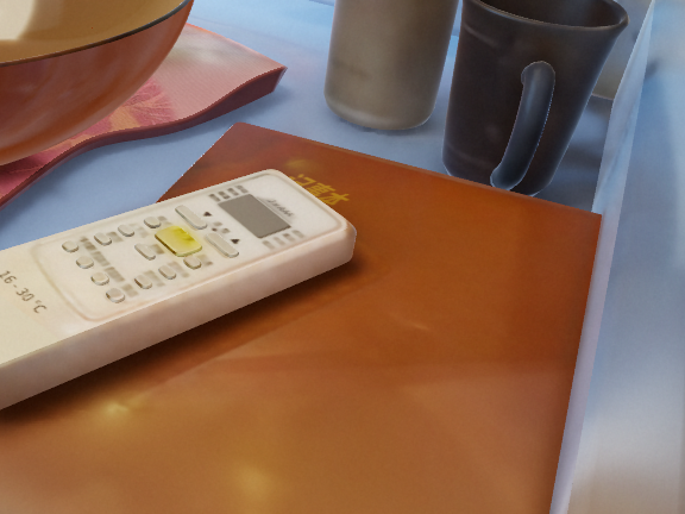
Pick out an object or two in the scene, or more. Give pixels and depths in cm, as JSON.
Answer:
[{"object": "white remote control", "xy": [214, 240], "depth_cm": 25.7}]

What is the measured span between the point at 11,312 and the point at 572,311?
0.635 feet

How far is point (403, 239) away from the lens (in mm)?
307

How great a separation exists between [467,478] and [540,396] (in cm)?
4.4

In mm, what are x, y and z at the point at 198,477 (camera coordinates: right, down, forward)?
(-39, 60, 201)

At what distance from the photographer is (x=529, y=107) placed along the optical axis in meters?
0.335

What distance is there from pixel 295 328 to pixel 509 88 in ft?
0.580

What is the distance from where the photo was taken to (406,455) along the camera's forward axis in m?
0.217

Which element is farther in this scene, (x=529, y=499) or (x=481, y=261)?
(x=481, y=261)

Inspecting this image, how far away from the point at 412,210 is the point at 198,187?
0.094 m

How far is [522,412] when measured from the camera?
236 millimetres

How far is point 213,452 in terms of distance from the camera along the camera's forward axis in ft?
0.685

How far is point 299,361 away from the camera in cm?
24.2

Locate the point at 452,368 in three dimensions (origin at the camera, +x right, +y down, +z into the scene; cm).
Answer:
(3.6, 3.7, 24.8)

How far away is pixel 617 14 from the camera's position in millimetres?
371

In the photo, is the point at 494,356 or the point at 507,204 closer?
the point at 494,356

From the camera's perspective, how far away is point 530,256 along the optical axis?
30.6 centimetres

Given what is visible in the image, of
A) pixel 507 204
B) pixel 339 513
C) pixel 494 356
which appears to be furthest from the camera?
pixel 507 204
